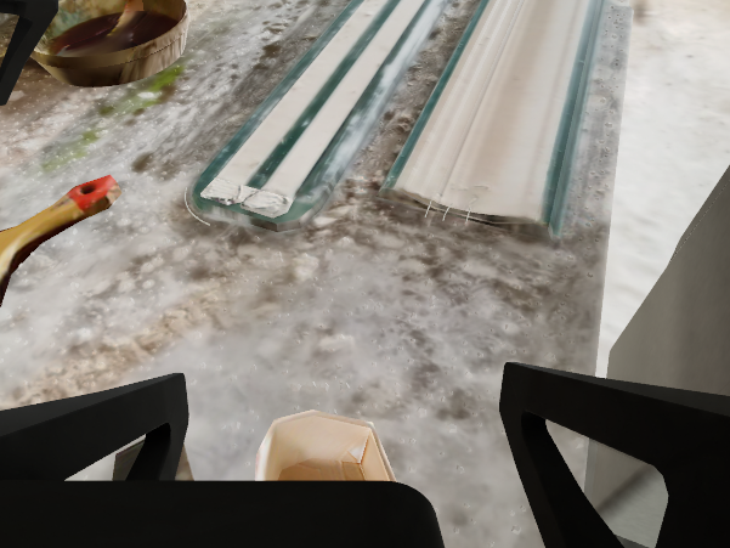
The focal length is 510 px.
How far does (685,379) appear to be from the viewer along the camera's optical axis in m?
0.29

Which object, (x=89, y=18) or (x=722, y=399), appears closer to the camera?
(x=722, y=399)

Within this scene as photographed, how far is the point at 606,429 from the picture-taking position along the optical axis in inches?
3.41

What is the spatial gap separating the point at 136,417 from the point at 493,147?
458 millimetres

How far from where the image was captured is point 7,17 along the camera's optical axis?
732 mm

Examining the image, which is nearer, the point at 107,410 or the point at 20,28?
the point at 107,410

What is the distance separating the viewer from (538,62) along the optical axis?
0.60 metres

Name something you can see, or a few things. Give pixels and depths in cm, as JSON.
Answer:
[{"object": "wide molding strip", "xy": [469, 152], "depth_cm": 49.4}, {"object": "long narrow strip", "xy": [375, 43], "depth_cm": 63.9}]

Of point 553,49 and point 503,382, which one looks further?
point 553,49

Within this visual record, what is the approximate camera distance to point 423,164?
1.555 feet

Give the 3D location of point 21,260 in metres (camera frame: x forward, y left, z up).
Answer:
(0.408, 0.286, 0.011)

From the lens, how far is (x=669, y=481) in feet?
0.24

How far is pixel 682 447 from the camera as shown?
0.07 metres

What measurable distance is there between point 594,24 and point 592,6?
0.04 m

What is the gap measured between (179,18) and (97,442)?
2.380 feet

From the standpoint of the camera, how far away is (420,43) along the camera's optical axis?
654 mm

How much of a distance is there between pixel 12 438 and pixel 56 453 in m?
0.01

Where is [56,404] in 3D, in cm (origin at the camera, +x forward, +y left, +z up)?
(8.1, 5.1, -2.2)
